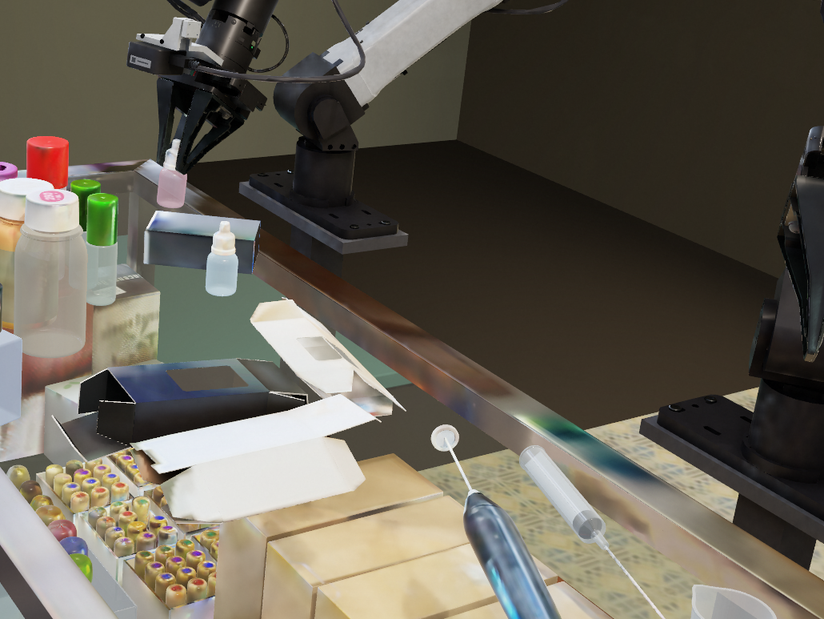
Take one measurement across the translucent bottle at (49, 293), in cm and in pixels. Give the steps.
Real span ≈ 9.9 cm
Edges: (48, 357), (51, 232)
Span in pixels = √((51 - 48)² + (357 - 232)²) = 125 px
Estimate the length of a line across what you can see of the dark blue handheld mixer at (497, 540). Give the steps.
Real span ≈ 3.1 cm
Edges: (474, 552), (518, 531)
Span in pixels = √((518 - 474)² + (552 - 531)²) = 49 px
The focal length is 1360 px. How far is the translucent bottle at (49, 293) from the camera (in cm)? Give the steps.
Distance from the camera = focal length · real span / span in pixels = 1360 · 9.9 / 125 = 107.7 cm
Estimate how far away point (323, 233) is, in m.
1.373
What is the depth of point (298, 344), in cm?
104.6
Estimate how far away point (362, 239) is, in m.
1.360
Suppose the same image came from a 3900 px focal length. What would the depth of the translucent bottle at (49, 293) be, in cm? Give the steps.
Distance from the camera = focal length · real span / span in pixels = 3900 · 9.9 / 125 = 308.9 cm
